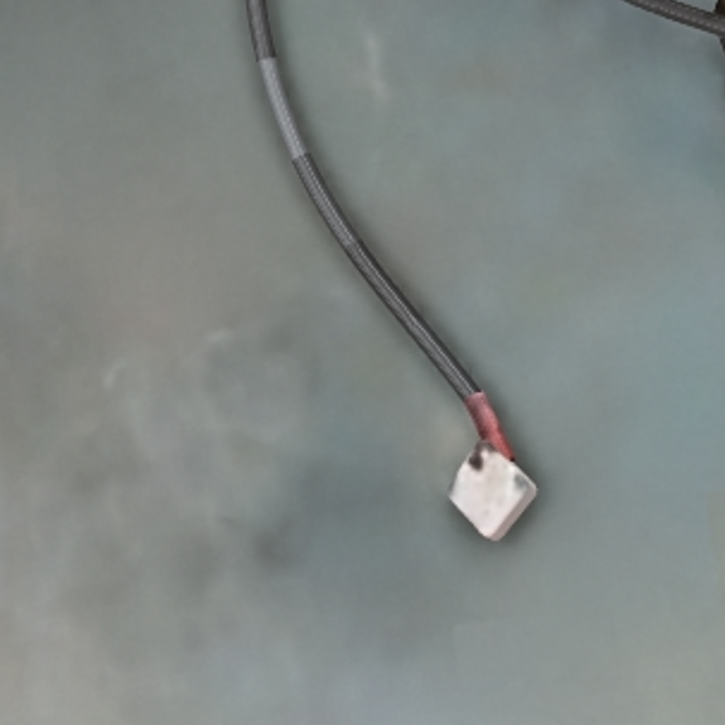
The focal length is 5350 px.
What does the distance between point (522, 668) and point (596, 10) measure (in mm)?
234

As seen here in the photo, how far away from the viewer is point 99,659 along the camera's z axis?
1914mm

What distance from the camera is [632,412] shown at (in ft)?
6.127

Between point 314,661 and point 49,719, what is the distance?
10.2cm

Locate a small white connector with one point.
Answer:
[482, 477]

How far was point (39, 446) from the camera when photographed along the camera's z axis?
1.933m

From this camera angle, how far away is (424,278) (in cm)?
189.8

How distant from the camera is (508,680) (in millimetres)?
1867

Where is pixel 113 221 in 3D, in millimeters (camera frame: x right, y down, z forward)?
(-90, -51, 1937)

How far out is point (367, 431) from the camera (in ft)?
6.220

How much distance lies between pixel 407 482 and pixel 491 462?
3.8 cm

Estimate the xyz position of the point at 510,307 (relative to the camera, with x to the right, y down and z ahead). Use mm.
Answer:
(52, -19, 1887)

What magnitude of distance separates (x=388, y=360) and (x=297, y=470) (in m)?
0.051

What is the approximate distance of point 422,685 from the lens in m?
1.876

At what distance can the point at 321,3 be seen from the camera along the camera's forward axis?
192.5 centimetres
